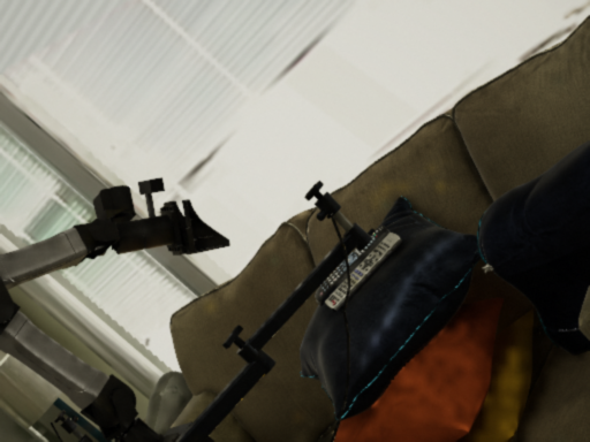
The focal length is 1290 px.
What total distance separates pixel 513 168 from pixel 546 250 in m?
0.262

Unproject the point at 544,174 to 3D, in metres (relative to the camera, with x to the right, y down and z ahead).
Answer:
(0.431, -0.081, 2.231)

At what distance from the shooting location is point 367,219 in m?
2.804

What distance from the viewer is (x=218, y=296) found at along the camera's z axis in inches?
130.52

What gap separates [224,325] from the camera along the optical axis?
3280 millimetres

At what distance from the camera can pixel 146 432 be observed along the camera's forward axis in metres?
2.217

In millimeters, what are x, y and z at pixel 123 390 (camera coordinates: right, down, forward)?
(-293, 291, 2215)

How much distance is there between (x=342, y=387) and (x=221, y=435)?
102.8 centimetres

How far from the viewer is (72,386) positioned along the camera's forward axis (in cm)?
219.3

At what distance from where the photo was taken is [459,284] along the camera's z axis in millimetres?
2366

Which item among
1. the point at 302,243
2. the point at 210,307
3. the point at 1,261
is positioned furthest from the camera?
the point at 210,307

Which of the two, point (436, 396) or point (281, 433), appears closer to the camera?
point (436, 396)

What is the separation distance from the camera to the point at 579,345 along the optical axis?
7.549 ft

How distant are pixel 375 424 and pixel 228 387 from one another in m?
0.565

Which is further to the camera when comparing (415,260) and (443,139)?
(443,139)

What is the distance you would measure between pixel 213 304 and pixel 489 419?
1.175 m

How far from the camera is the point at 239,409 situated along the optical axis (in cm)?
332.4
